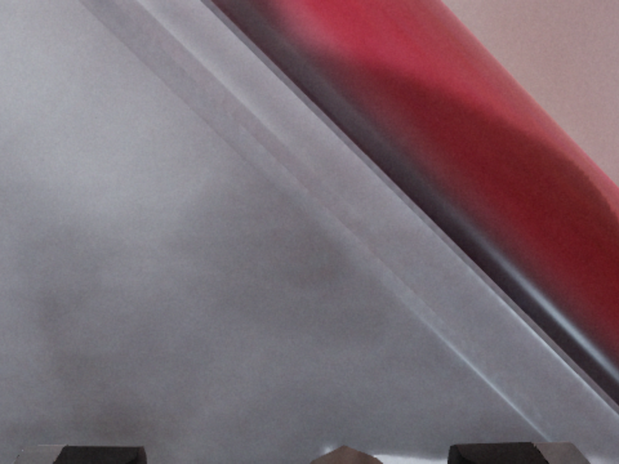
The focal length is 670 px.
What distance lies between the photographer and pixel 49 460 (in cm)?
7.8

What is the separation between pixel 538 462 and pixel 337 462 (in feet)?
0.086

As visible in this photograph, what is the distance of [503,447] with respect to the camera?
8.3 cm

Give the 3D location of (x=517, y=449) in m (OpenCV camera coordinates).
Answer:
(0.025, 0.026, 0.083)

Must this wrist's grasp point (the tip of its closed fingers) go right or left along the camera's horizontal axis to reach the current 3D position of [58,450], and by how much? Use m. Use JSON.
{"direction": "left", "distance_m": 0.029}

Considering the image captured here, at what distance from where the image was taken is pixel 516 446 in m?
0.083

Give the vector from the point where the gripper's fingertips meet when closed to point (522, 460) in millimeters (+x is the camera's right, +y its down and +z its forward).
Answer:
(27, -7, -9)

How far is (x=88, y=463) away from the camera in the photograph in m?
0.078

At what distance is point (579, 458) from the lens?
0.264 ft

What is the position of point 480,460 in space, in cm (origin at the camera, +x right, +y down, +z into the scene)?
(2.0, 2.7, 8.0)

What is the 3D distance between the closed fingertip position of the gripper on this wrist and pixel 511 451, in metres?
0.028

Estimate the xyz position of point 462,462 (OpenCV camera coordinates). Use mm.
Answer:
(18, 27, 81)

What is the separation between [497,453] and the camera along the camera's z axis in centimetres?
8.2

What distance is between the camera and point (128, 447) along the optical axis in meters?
0.082

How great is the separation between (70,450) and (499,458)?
0.169 ft

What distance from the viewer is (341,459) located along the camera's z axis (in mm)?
69

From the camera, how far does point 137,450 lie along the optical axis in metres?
0.081
